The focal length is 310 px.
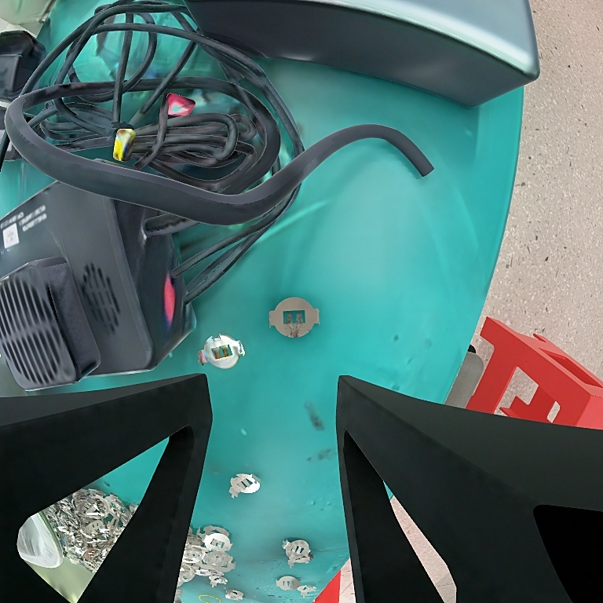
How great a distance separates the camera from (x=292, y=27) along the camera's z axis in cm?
7.8

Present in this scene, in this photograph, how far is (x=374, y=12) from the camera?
0.062 m

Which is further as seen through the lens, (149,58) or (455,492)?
(149,58)

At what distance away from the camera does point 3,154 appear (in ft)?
0.226

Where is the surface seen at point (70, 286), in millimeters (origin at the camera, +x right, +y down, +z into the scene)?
(-78, -5, 82)

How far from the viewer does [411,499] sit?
24mm

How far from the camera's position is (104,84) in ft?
0.278

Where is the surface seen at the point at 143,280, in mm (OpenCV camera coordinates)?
(-54, -7, 95)

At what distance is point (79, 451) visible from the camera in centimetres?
2.5

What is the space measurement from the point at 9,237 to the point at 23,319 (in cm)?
3.9

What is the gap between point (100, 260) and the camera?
0.273 ft

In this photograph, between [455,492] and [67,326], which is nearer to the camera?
[455,492]

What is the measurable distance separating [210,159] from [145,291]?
0.171 ft

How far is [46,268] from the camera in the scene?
72 mm

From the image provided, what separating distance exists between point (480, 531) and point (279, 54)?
0.495ft

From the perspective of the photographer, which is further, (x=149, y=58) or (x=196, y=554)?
(x=196, y=554)

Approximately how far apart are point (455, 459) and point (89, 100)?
0.493ft
